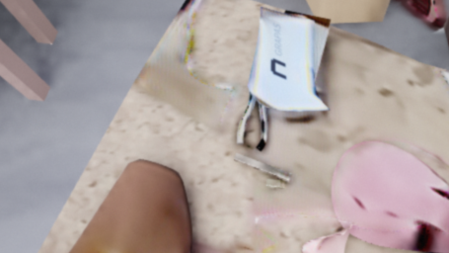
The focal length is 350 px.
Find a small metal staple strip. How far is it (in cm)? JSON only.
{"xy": [261, 166], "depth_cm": 61.2}
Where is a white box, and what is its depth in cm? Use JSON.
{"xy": [301, 54], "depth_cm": 65.8}
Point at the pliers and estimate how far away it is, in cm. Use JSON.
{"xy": [250, 103], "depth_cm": 65.4}
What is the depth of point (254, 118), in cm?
65.8
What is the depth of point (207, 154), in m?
0.631
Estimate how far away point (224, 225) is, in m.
0.584
